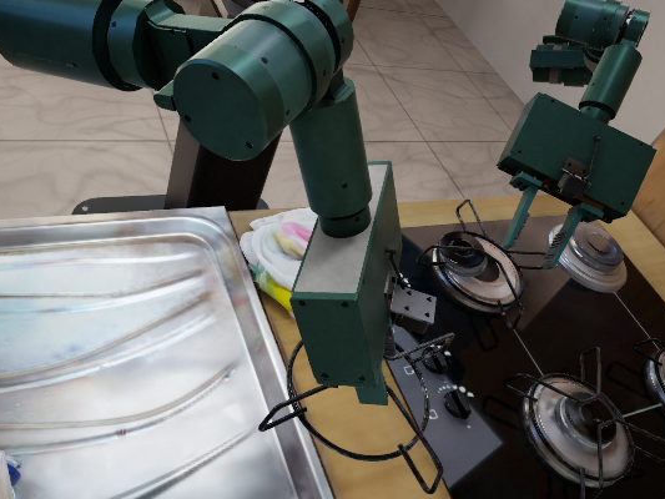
Operator: Checking: how far is the stepped disc at pixel (585,240) from my camera right now? Answer in millimeters. Use a full sentence.
Robot: Seen from the camera, the stepped disc at pixel (585,240) lies at a depth of 954 millimeters.
Operator: Which is nearer in depth, the point at (353,362) or the point at (182,114)? Use a full sentence.
Robot: Of the point at (353,362) and the point at (182,114), the shallower in depth is the point at (182,114).
Operator: what's the real distance the point at (644,479) to the stepped disc at pixel (585,240)
Answer in millimeters. Use a full sentence.
Robot: Measured point to point, the point at (644,479) and the stepped disc at pixel (585,240) are 368 millimeters apart.
Operator: What's farther from the viewpoint: the point at (588,35) or the point at (152,479)? Use a full sentence.
Robot: Measured from the camera, the farther of the point at (588,35) and the point at (152,479) is the point at (588,35).
